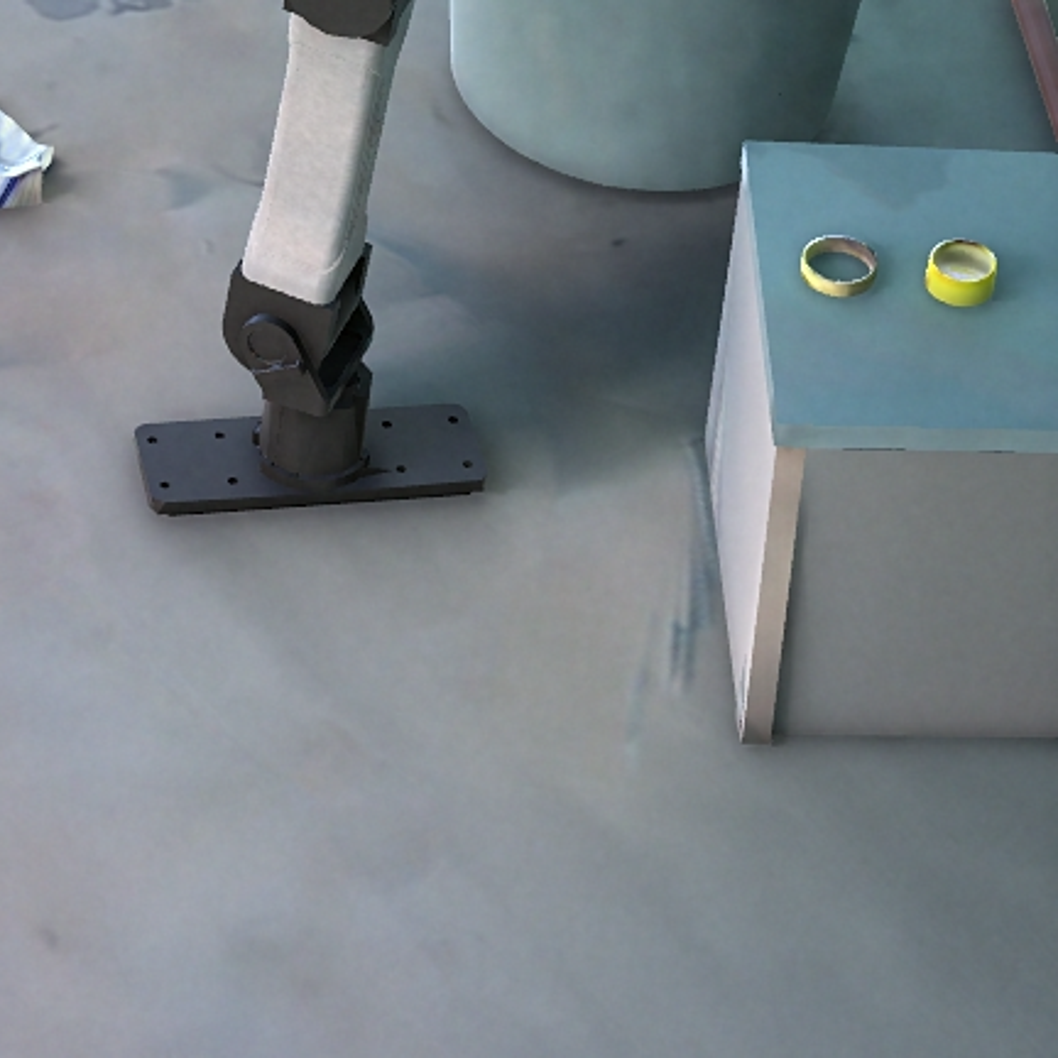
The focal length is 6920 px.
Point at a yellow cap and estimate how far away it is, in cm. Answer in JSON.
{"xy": [963, 263], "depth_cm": 385.2}
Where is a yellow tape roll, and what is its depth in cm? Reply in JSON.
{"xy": [841, 290], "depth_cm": 382.5}
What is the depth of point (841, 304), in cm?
382.3
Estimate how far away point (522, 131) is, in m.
4.259
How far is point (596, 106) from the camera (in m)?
4.211
